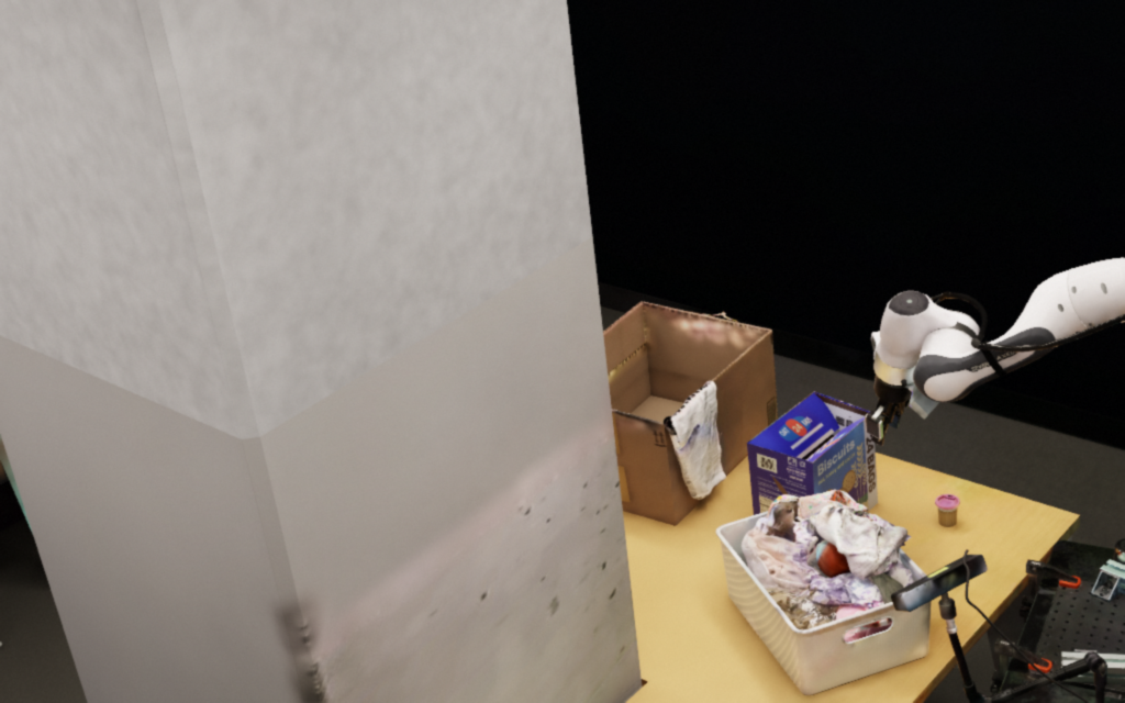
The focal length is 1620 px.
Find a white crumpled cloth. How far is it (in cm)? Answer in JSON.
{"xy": [839, 526], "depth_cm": 309.6}
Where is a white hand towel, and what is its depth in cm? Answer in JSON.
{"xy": [703, 469], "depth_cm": 355.4}
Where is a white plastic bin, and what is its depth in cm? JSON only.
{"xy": [842, 664], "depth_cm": 302.4}
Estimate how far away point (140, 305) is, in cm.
224.9
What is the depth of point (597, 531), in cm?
289.6
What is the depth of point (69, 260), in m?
2.328
